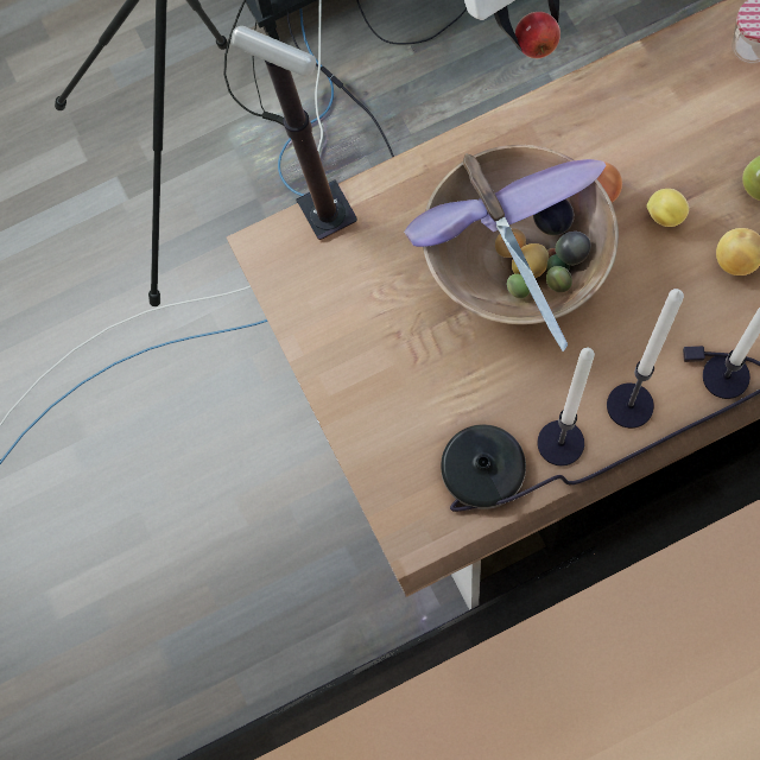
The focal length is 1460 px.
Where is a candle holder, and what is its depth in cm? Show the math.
Location: (633, 397)
Opposite edges: (609, 394), (650, 394)
Size in pixels = 650 - 609 = 41 px
True size ~ 6.8 cm
Depth = focal length * true size / size in pixels = 1460 * 6.8 / 41 = 242.1 cm
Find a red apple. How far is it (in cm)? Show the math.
Location: (544, 30)
Opposite edges: (537, 11), (537, 58)
Size in pixels = 58 - 11 = 47 px
True size ~ 7.9 cm
Depth = focal length * true size / size in pixels = 1460 * 7.9 / 47 = 245.4 cm
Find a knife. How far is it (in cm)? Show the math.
Location: (513, 245)
Opposite edges: (465, 154), (567, 346)
Size in pixels = sqrt((567 - 465)**2 + (346 - 154)**2) = 217 px
True size ~ 36.9 cm
Depth = focal length * true size / size in pixels = 1460 * 36.9 / 217 = 248.3 cm
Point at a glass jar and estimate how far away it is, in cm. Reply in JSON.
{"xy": [743, 45], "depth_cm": 254.5}
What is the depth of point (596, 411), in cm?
242.7
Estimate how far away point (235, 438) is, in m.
3.40
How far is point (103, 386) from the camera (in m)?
3.46
